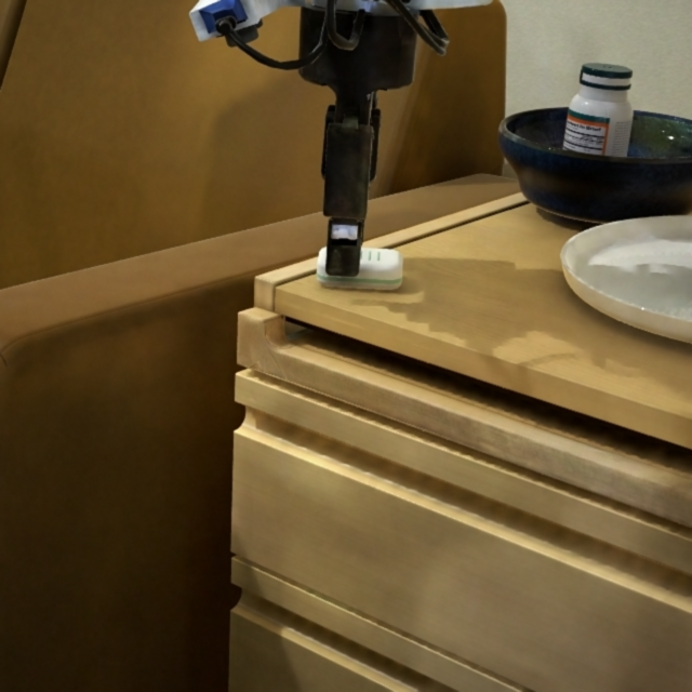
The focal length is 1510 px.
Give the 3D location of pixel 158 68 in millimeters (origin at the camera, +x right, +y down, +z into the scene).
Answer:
(-201, -298, 1623)

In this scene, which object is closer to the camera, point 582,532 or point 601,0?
point 582,532

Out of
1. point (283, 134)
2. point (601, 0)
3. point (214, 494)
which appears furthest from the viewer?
point (601, 0)

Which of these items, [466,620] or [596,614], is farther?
[466,620]

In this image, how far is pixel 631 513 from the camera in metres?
0.851

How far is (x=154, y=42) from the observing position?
5.355 feet

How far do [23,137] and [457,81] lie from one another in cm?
54.9

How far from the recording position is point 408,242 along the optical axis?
111.3cm

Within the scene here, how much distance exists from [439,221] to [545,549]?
34.7 cm

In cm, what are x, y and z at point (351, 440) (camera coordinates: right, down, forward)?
(0.4, 6.1, 96.6)

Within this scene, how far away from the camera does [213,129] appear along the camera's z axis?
1.563 meters

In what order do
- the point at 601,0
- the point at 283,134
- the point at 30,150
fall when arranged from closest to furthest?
the point at 283,134, the point at 601,0, the point at 30,150

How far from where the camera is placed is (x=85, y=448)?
1045 millimetres

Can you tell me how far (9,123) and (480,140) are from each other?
1.889ft

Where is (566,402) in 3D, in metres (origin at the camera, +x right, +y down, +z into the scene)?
(0.128, 0.033, 0.878)

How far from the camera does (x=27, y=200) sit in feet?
5.658

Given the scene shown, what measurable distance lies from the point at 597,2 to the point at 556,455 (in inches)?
34.56

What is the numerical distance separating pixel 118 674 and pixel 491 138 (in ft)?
2.256

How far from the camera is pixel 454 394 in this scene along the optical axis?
0.941 metres

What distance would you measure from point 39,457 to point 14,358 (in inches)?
3.06

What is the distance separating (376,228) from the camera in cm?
128.3

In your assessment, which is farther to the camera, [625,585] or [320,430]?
[320,430]

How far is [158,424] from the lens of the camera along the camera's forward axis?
1097 millimetres
